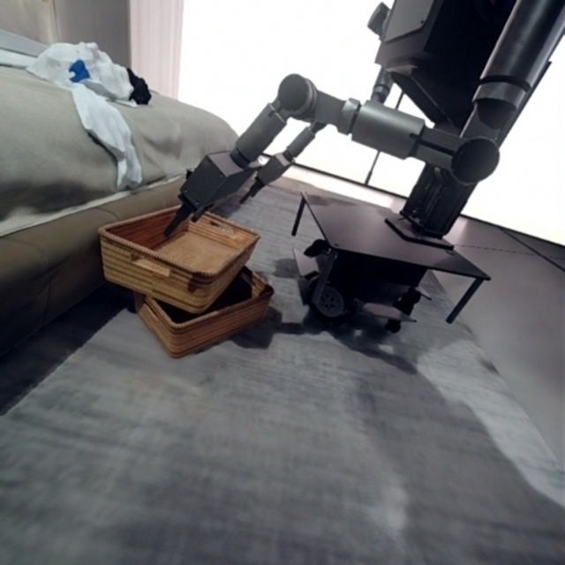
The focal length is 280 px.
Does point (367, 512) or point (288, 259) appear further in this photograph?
point (288, 259)

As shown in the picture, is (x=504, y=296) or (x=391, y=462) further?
(x=504, y=296)

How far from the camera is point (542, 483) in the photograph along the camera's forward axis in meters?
0.688

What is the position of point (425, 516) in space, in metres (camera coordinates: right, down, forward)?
(0.283, 0.463, 0.560)

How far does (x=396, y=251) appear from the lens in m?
0.796

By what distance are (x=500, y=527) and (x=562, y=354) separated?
108.3cm

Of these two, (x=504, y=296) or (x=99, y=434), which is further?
(x=504, y=296)

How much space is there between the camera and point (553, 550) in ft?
1.862

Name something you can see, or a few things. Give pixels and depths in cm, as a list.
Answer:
- white clothes [51, 64]: 84.5 cm
- black clothes [137, 82]: 102.5 cm
- brown woven basket [212, 254]: 93.0 cm

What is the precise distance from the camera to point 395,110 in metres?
0.402

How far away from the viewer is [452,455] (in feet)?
2.264

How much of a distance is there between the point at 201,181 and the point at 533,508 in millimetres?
969

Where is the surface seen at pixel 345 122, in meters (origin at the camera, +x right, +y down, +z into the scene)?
(0.094, -0.239, 0.421)

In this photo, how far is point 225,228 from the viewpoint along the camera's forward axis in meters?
1.461

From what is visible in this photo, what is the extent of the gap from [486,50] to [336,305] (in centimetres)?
69.2

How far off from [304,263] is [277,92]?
62.3 centimetres

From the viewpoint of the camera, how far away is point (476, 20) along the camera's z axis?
0.567 m

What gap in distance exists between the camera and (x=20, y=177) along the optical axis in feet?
1.853
